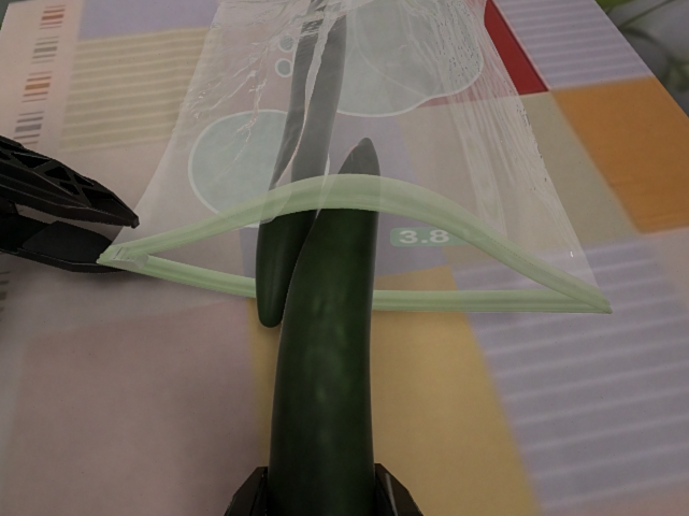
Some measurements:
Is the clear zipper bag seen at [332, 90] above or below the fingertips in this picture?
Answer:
The clear zipper bag seen at [332, 90] appears above the fingertips in the picture.
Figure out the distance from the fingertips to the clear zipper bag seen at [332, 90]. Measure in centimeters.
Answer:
Looks like 15.4 cm.
